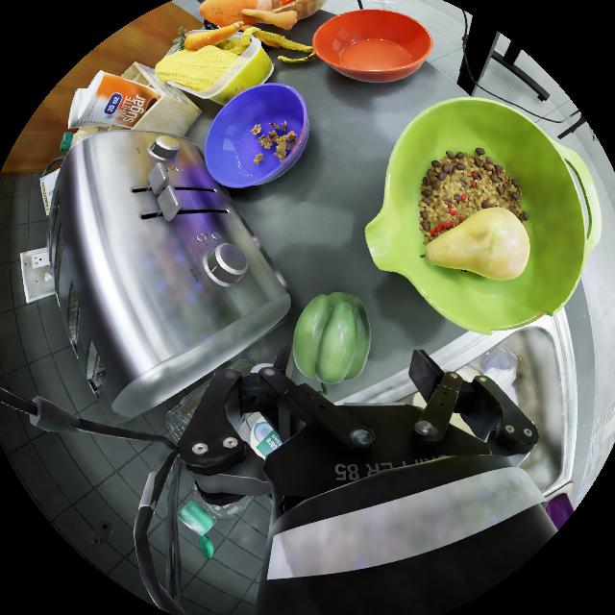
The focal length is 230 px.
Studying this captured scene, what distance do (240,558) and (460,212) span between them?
0.581 meters

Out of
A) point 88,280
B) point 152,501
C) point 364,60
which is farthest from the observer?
point 364,60

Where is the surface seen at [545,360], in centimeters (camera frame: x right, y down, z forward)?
(35.2, 7.9, 20.5)

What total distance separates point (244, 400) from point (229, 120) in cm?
32.6

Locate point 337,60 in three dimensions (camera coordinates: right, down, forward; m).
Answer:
(0.039, -0.321, 0.174)

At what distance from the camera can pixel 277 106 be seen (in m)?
0.216

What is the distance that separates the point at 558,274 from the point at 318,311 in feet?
0.773

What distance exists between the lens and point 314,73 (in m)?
0.193

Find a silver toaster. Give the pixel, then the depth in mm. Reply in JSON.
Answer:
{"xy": [117, 281], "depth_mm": 120}

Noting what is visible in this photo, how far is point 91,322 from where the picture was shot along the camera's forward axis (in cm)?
11.8

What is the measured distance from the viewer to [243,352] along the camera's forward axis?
33.9 cm

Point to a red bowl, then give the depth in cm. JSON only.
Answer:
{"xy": [339, 47], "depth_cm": 16.3}

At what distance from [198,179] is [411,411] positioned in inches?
11.09

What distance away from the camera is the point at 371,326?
0.260 meters

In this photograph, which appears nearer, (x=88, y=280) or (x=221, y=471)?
(x=221, y=471)

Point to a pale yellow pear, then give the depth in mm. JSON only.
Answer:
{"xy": [492, 230], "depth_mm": 135}

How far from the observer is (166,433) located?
11.22 inches

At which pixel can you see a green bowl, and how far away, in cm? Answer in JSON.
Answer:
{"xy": [551, 228], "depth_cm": 12.4}

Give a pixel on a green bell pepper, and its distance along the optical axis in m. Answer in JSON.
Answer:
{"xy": [335, 325], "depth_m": 0.194}

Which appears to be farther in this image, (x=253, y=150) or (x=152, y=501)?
(x=253, y=150)

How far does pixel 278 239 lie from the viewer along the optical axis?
27.3 cm

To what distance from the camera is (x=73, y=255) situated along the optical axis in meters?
0.116
